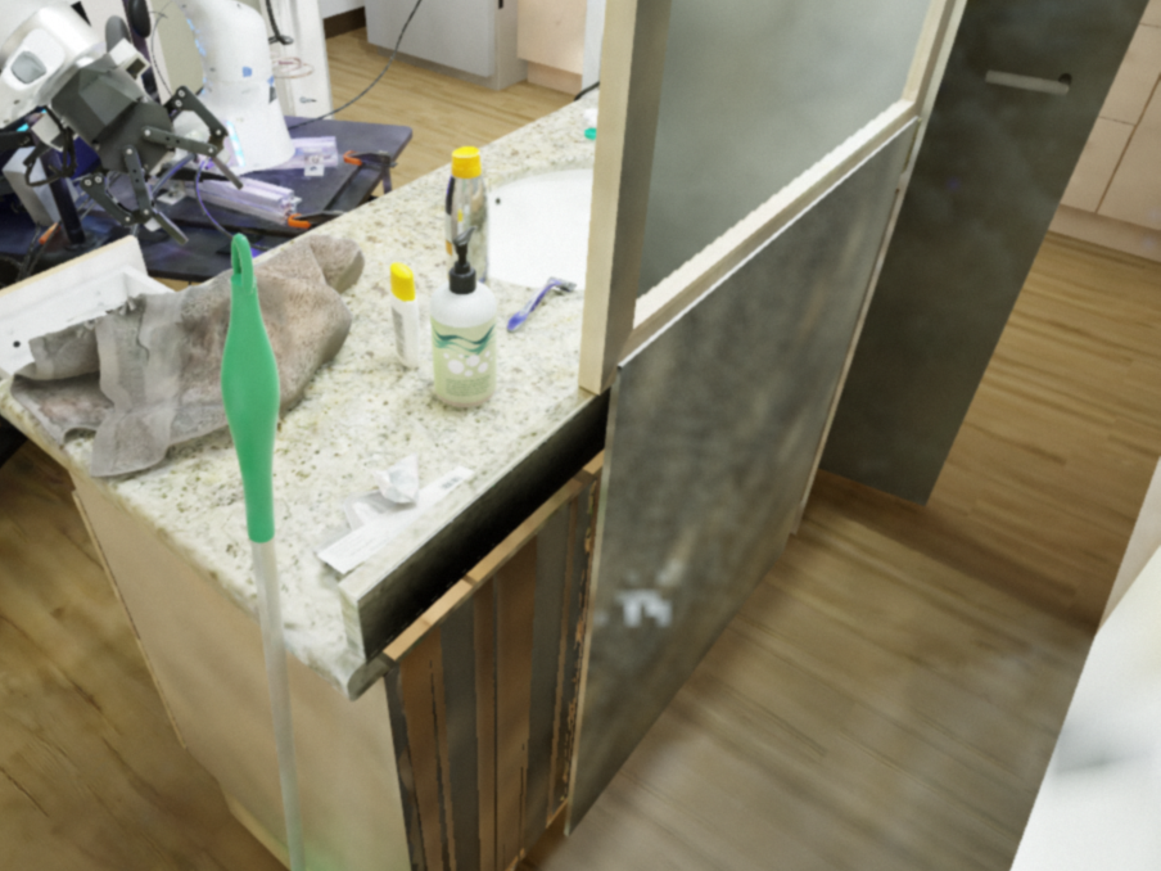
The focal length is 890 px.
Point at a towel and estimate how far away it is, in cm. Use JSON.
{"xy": [104, 379], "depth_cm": 91.5}
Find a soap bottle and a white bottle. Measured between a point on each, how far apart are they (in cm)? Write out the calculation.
Soap bottle: pixel (455, 333), depth: about 86.8 cm
White bottle: pixel (410, 321), depth: about 93.9 cm
Gap across the image: about 5.5 cm
Depth gap = 93.9 - 86.8 = 7.1 cm
Straight-line distance = sqrt(gap across the image^2 + depth gap^2) = sqrt(5.5^2 + 7.1^2) = 9.0 cm
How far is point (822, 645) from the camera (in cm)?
171.3
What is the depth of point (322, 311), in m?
0.948
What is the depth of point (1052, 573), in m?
1.853
